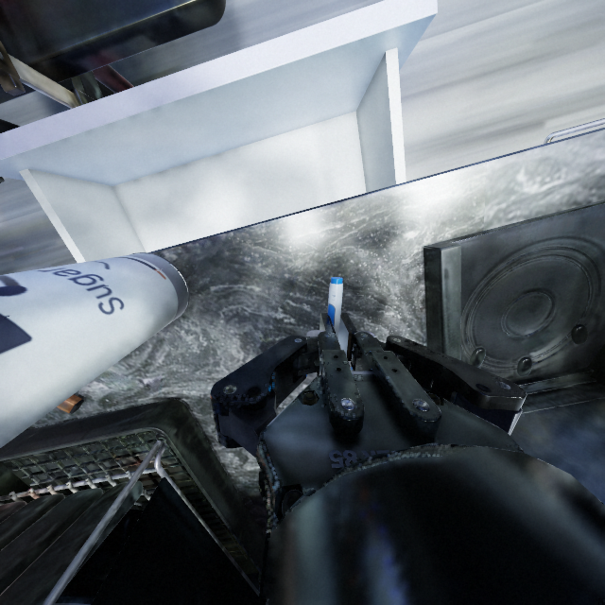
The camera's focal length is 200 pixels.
Measured from the camera, is the marker located at 337,286 farther than the spot at 45,439? Write 1 for yes and 0 for no.

0

Measured from the camera, is the spot at 28,231 farther than the spot at 556,3? Write 1 for yes and 0 for no.

1

Measured from the camera, is the spot at 9,217 farther than the spot at 470,265? Write 1 for yes and 0 for no.

1

Measured from the camera, is the spot at 95,516 farther than the spot at 149,139? Write 1 for yes and 0 for no.

0

Not the pixel distance, the real one: how far is the spot at 556,3 from the marker located at 337,286? Tell me briefly.

59.0 inches

